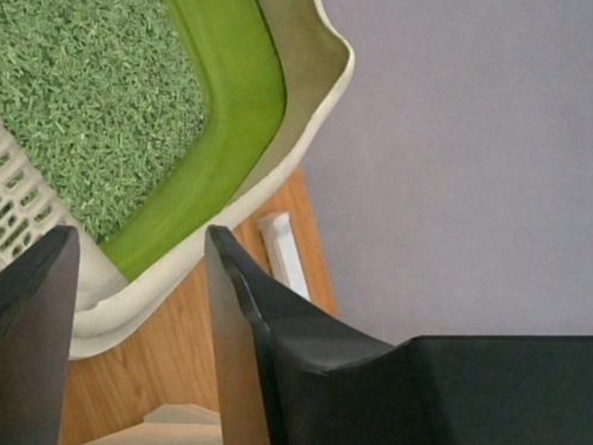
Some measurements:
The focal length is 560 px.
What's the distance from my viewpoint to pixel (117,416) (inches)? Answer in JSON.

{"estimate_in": 16.6}

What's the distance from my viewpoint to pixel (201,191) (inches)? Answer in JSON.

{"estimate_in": 18.0}

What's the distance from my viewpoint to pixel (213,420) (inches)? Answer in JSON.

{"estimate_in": 15.1}

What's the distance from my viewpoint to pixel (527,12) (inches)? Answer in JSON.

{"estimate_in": 21.6}

